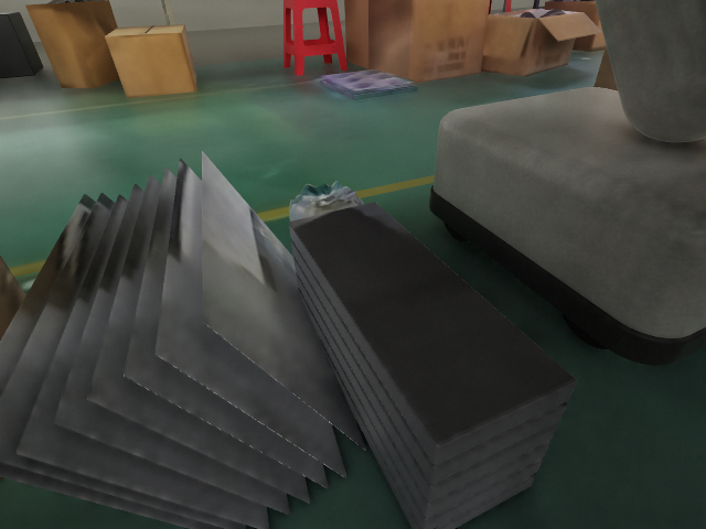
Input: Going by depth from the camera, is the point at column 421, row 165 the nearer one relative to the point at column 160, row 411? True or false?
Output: false
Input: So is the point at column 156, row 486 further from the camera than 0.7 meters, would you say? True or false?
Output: false
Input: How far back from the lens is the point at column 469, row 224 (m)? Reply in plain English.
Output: The point at column 469, row 224 sits 0.815 meters from the camera.
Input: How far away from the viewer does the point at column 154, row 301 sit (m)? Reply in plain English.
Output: In this image, the depth of the point at column 154, row 301 is roughly 0.398 meters.
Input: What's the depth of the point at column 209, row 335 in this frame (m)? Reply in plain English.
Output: The estimated depth of the point at column 209, row 335 from the camera is 0.397 meters.
